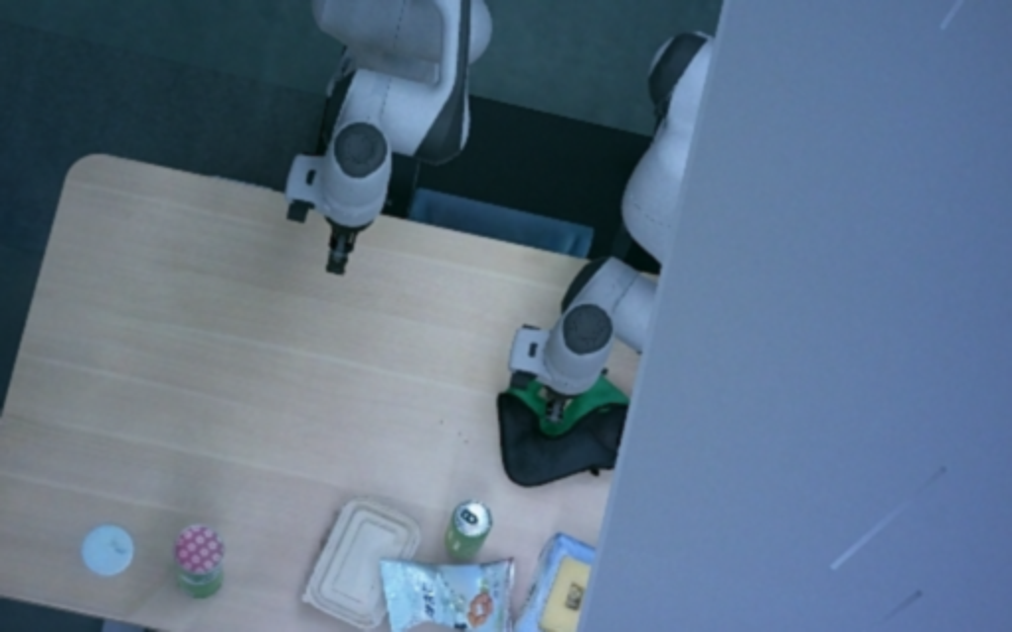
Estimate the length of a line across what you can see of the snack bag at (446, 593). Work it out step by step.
Real size ≈ 8.9 cm
Opposite edges: (446, 564), (446, 626)
Apparent size = 626 - 564 = 62 px
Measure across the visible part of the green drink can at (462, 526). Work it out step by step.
Real size ≈ 5.9 cm
Opposite edges: (448, 521), (487, 537)
Apparent size = sqrt((487 - 448)^2 + (537 - 521)^2) = 42 px
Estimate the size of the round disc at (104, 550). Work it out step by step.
Real size ≈ 7.3 cm
Opposite edges: (81, 550), (132, 550)
Apparent size = 132 - 81 = 51 px
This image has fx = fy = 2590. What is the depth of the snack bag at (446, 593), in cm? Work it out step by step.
Depth = focal length * real size / apparent size = 2590 * 8.9 / 62 = 371.8 cm
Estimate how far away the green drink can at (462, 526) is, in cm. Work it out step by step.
Depth = focal length * real size / apparent size = 2590 * 5.9 / 42 = 363.8 cm
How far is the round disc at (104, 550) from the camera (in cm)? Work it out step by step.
Depth = focal length * real size / apparent size = 2590 * 7.3 / 51 = 370.7 cm
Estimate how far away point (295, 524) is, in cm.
378.8
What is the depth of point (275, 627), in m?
3.74
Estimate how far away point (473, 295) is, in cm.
392.4
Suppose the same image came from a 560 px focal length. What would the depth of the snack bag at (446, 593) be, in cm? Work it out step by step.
Depth = focal length * real size / apparent size = 560 * 8.9 / 62 = 80.4 cm
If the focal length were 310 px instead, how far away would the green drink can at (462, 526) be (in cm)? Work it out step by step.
Depth = focal length * real size / apparent size = 310 * 5.9 / 42 = 43.5 cm
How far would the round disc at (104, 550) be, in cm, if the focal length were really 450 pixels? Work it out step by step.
Depth = focal length * real size / apparent size = 450 * 7.3 / 51 = 64.4 cm
